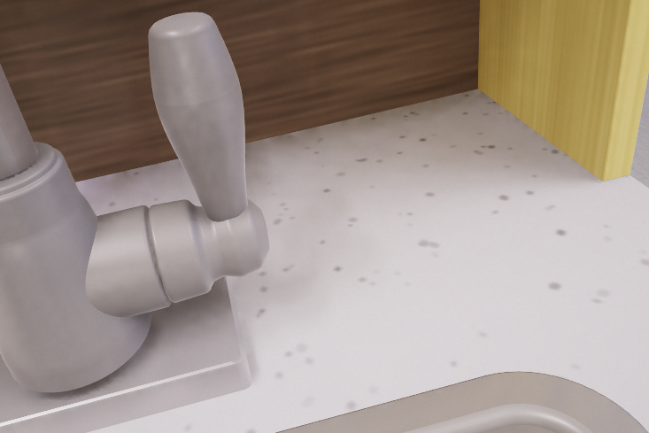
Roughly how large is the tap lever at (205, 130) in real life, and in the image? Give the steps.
True span ~ 5.5 cm
Endpoints: (177, 14), (228, 219)
Apparent span = sqrt((228 - 177)**2 + (219 - 14)**2) = 211 px
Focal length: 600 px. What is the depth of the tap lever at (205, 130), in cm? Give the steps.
Depth = focal length * true span / apparent span = 600 * 5.5 / 211 = 15.6 cm
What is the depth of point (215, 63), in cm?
14.2
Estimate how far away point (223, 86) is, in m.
0.14
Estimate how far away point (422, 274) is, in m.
0.21
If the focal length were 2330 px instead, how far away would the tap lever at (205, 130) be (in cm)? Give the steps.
Depth = focal length * true span / apparent span = 2330 * 5.5 / 211 = 60.7 cm
